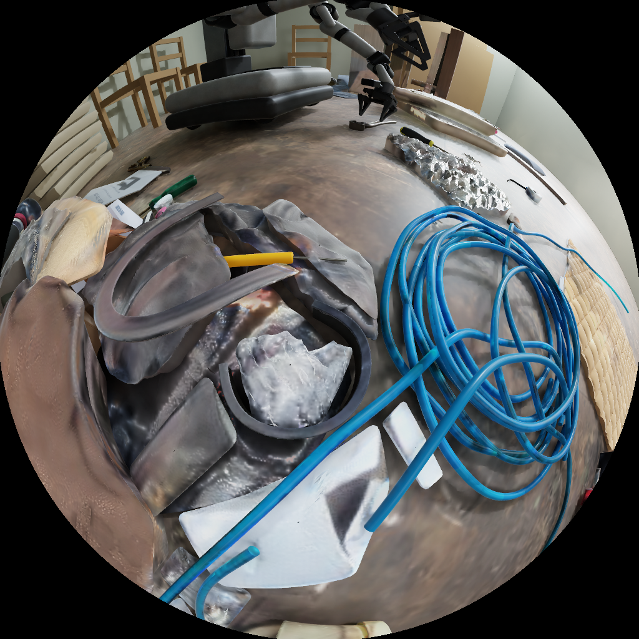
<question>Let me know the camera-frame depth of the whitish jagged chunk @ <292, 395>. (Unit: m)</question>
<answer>0.149</answer>
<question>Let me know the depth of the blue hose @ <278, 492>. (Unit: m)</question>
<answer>0.109</answer>
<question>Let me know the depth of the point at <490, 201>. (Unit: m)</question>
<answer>0.322</answer>
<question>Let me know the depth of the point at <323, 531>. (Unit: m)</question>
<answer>0.108</answer>
